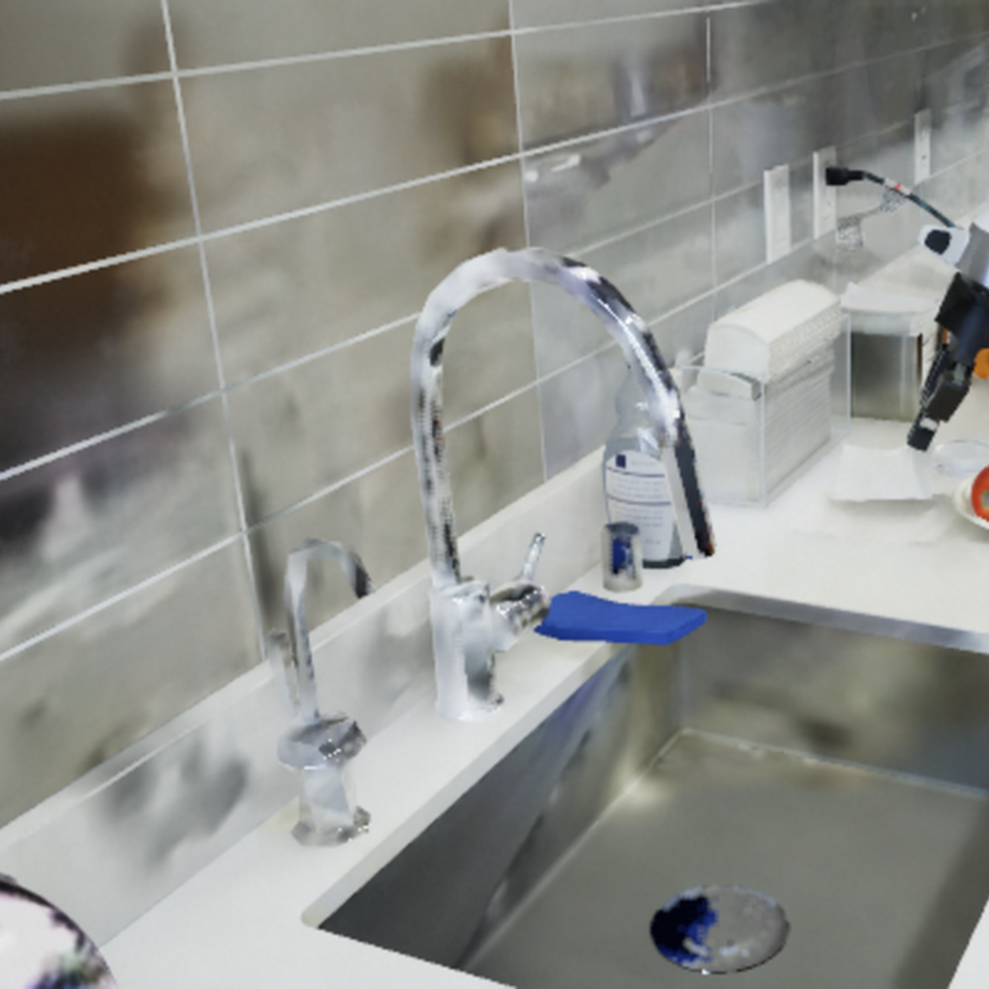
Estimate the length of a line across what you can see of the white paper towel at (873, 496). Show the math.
Real span ≈ 9.3 cm
Edges: (871, 450), (876, 541)
Apparent span = √((876 - 871)² + (541 - 450)²) = 91 px
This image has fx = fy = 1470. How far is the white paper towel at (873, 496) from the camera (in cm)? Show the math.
Depth = focal length × real span / apparent span = 1470 × 9.3 / 91 = 150.2 cm
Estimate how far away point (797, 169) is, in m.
1.879
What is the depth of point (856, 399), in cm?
188.0
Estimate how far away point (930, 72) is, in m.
2.345
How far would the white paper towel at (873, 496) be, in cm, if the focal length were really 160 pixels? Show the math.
Depth = focal length × real span / apparent span = 160 × 9.3 / 91 = 16.4 cm
